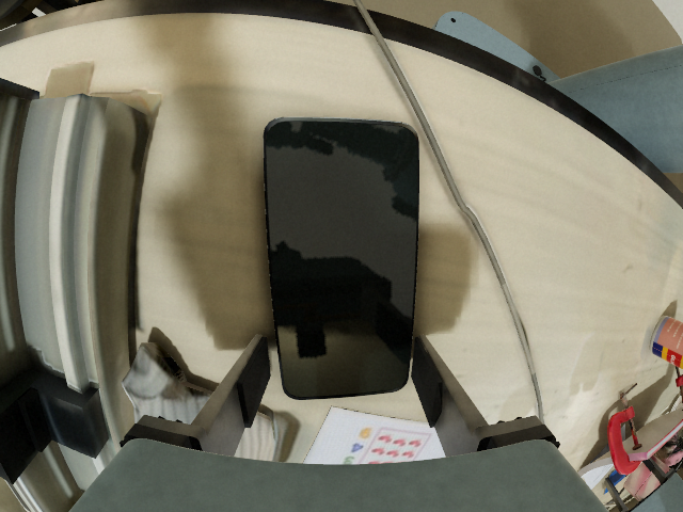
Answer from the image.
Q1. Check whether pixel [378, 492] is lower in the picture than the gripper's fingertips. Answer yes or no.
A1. yes

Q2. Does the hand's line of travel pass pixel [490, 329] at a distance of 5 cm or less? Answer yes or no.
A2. no

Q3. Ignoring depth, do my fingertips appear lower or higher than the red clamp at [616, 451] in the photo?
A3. higher

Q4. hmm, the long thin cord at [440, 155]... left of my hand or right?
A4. right

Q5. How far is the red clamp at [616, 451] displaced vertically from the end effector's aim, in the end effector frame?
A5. down: 19.1 cm

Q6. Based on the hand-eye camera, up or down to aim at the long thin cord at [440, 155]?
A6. up

